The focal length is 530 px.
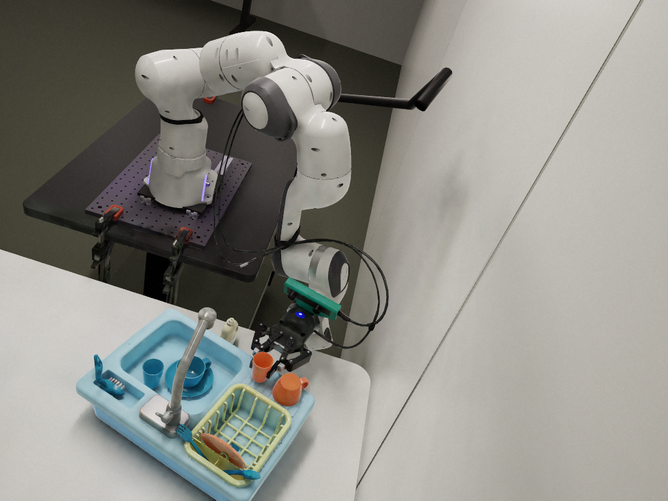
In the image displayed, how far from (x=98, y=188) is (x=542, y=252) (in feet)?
3.939

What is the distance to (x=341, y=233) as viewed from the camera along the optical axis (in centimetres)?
286.9

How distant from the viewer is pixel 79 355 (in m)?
1.127

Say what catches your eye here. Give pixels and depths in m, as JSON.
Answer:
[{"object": "yellow-green dish rack", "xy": [220, 462], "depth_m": 0.944}, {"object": "orange cup", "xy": [286, 389], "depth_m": 1.032}, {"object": "grey toy faucet", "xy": [166, 420], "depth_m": 0.909}, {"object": "blue utensil", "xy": [110, 383], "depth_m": 0.998}, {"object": "orange tumbler", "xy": [261, 367], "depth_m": 1.084}]

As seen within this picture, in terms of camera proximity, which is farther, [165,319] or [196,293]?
[196,293]

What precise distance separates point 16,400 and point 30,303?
256 mm

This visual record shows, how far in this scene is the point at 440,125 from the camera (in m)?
1.531

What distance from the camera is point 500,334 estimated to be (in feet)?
1.936

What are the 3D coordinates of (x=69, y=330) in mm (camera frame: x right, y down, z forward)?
(-585, 177, 1168)

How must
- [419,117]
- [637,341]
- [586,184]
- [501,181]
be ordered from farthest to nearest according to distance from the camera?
1. [419,117]
2. [501,181]
3. [586,184]
4. [637,341]

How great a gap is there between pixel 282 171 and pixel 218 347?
0.751m

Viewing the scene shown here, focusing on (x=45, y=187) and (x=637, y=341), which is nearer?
(x=637, y=341)

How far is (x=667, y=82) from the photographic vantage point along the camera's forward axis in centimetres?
41.9

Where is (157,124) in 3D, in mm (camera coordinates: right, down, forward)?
(-577, -413, 1727)

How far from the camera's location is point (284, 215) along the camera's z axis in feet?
3.780

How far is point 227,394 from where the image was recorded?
1029 millimetres

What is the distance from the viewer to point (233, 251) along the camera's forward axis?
134.5cm

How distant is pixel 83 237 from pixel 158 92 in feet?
4.631
